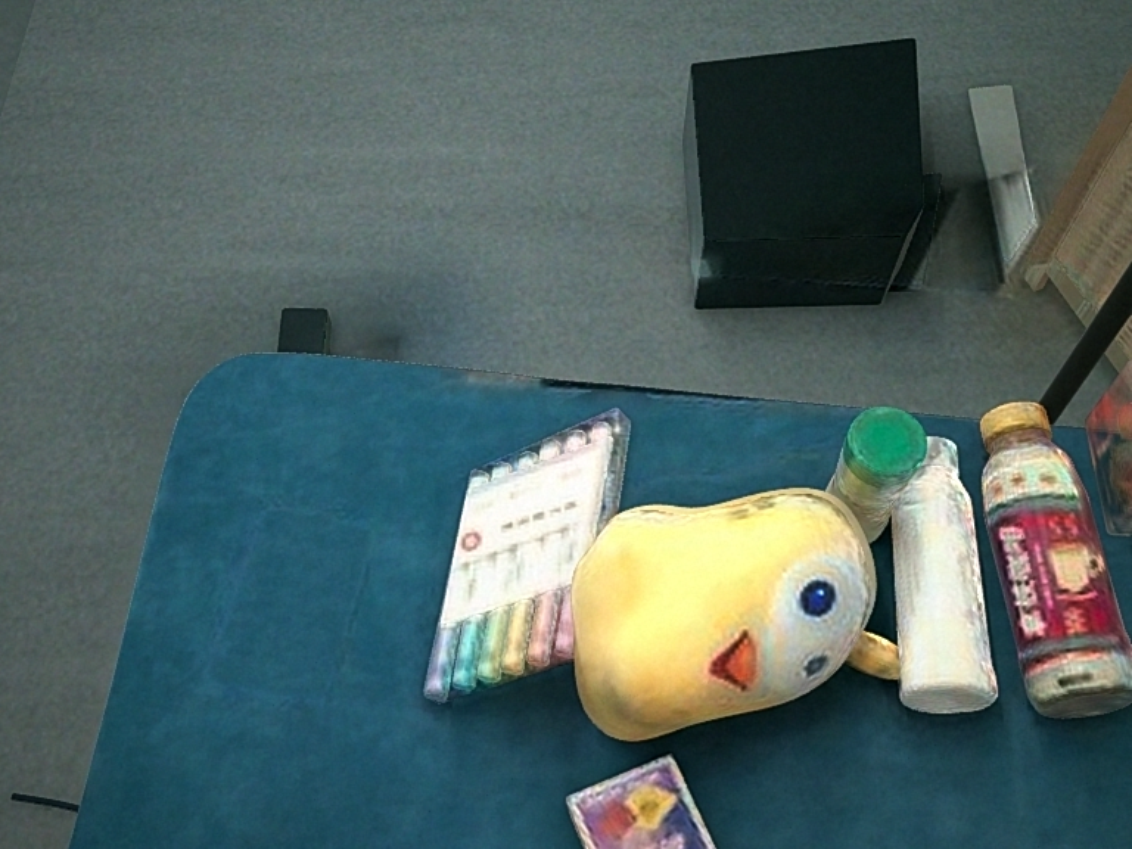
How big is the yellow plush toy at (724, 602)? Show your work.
Actual size ≈ 16.6 cm
Endpoints: (573, 639), (873, 567)
Size in pixels = √((873 - 573)² + (639 - 567)²) = 309 px
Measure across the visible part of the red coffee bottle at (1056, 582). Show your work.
Actual size ≈ 16.4 cm
Endpoints: (1019, 430), (1090, 716)
Size in pixels = √((1090 - 1019)² + (716 - 430)²) = 295 px
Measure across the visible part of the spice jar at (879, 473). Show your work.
Actual size ≈ 4.1 cm
Endpoints: (841, 451), (906, 488)
Size in pixels = √((906 - 841)² + (488 - 451)²) = 75 px
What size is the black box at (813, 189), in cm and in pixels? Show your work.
Actual size ≈ 36.4 cm
Endpoints: (804, 50), (821, 306)
Size in pixels = √((821 - 804)² + (306 - 50)²) = 257 px
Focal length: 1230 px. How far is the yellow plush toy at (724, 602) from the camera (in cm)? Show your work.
Distance = focal length · actual size / size in pixels = 1230 · 16.6 / 309 = 66.1 cm
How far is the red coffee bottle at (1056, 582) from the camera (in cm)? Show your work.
Distance = focal length · actual size / size in pixels = 1230 · 16.4 / 295 = 68.4 cm
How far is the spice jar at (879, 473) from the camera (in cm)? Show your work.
Distance = focal length · actual size / size in pixels = 1230 · 4.1 / 75 = 67.2 cm
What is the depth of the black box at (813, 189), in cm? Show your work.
Distance = focal length · actual size / size in pixels = 1230 · 36.4 / 257 = 174.2 cm
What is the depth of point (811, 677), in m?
0.634
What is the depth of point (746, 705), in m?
0.628
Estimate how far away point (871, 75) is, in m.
1.706
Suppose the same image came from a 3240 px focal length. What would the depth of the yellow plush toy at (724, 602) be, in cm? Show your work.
Distance = focal length · actual size / size in pixels = 3240 · 16.6 / 309 = 174.1 cm
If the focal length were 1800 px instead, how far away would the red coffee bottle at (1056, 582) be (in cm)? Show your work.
Distance = focal length · actual size / size in pixels = 1800 · 16.4 / 295 = 100.1 cm
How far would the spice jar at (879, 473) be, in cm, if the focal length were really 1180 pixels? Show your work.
Distance = focal length · actual size / size in pixels = 1180 · 4.1 / 75 = 64.5 cm
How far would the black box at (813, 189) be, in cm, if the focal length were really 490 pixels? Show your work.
Distance = focal length · actual size / size in pixels = 490 · 36.4 / 257 = 69.4 cm
